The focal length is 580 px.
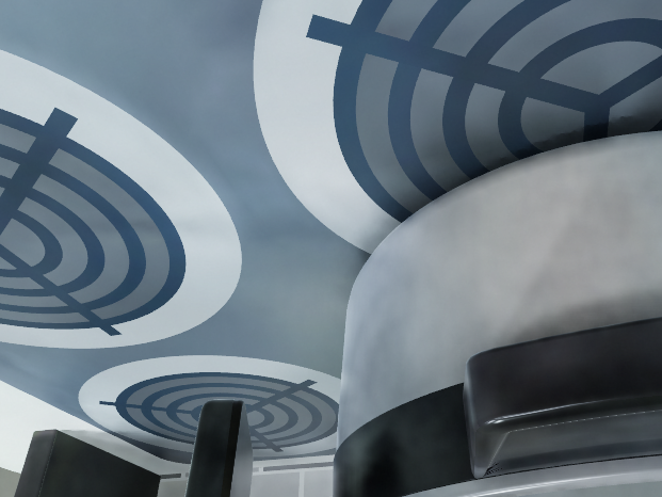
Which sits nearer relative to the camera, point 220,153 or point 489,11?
point 489,11

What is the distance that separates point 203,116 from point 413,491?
0.07 m

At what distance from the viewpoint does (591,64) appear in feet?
0.30

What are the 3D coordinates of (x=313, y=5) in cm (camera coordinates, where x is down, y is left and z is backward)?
(-3.6, 0.2, -8.5)

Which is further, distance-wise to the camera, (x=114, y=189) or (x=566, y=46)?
(x=114, y=189)

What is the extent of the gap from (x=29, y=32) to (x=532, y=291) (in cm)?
8.6

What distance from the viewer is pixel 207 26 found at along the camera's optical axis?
88 millimetres

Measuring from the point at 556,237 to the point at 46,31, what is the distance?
0.09m

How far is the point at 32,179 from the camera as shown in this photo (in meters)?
0.12

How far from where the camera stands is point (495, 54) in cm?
9.2

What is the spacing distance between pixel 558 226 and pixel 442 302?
0.86 inches

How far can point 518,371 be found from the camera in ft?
0.20

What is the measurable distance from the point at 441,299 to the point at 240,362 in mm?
109

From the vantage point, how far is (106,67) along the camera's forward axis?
0.10 m

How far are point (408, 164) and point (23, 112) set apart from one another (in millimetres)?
70

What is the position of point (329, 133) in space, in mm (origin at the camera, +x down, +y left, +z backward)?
(-21, 0, -106)

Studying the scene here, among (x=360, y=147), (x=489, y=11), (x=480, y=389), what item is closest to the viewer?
(x=480, y=389)

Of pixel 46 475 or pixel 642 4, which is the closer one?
pixel 642 4

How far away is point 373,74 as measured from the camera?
0.312ft

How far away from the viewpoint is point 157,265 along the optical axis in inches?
5.63

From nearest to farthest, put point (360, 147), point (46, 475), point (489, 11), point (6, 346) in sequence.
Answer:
point (489, 11)
point (360, 147)
point (6, 346)
point (46, 475)

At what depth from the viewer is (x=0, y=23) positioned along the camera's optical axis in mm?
89

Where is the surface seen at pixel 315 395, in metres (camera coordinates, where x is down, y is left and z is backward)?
(0.054, 0.006, -0.214)
